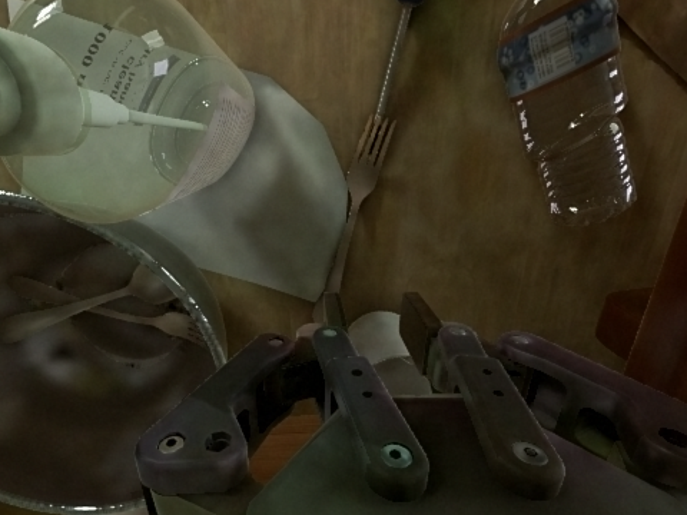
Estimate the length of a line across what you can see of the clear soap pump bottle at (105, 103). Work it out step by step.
Real size ~ 8.9 cm
Edge pixels: (17, 182), (197, 22)
Apparent size = sqrt((197 - 17)**2 + (182 - 22)**2) = 241 px
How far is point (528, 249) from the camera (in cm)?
34.2
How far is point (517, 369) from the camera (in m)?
0.114
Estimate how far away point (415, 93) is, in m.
0.290
